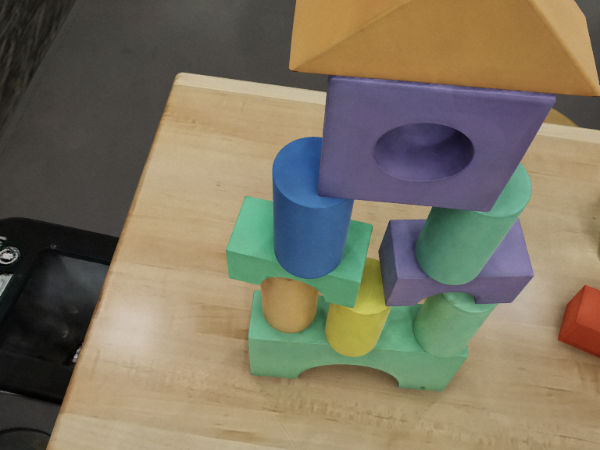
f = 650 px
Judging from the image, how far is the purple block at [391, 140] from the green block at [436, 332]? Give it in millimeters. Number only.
186
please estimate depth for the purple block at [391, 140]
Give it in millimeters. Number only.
266
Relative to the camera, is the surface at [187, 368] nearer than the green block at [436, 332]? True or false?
False
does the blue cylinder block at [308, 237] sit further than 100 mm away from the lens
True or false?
True
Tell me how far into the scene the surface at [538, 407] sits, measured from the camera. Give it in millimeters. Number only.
500
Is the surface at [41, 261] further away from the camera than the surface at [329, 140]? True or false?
True
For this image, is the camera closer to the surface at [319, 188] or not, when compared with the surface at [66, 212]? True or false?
True
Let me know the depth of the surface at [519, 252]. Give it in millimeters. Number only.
355
